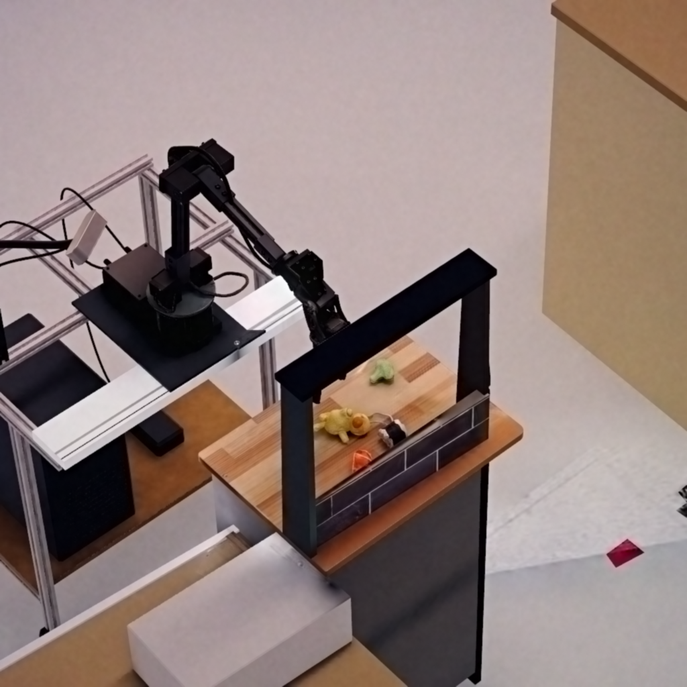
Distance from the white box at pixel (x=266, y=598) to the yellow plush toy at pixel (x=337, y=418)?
0.32m.
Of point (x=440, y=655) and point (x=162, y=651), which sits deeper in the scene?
Point (x=440, y=655).
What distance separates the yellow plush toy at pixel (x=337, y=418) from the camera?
3.73m.
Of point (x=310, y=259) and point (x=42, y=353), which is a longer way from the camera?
Point (x=42, y=353).
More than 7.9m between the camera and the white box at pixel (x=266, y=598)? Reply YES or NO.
NO.
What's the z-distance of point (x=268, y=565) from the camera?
3.60m.
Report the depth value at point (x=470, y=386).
3.68m.
